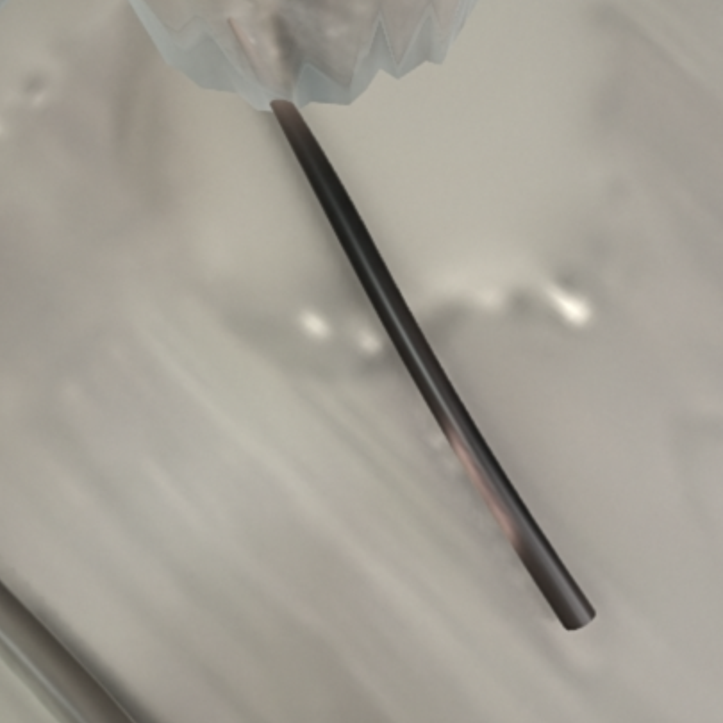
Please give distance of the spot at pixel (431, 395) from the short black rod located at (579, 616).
about 0.066 metres
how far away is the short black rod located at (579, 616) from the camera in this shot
about 0.122 metres
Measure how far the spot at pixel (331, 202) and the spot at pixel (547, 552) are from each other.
about 0.110 metres
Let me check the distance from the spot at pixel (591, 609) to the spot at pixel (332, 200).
about 0.128 metres
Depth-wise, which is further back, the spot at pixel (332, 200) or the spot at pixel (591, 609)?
the spot at pixel (332, 200)
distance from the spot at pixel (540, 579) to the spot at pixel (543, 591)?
about 0.004 metres
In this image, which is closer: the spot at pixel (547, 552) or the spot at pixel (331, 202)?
the spot at pixel (547, 552)
